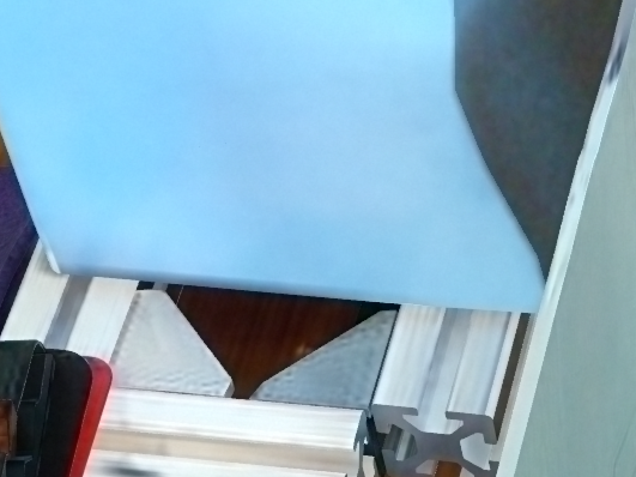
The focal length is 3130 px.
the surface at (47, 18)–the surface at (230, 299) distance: 0.169 meters
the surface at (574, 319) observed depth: 0.839 meters
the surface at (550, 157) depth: 0.953 meters
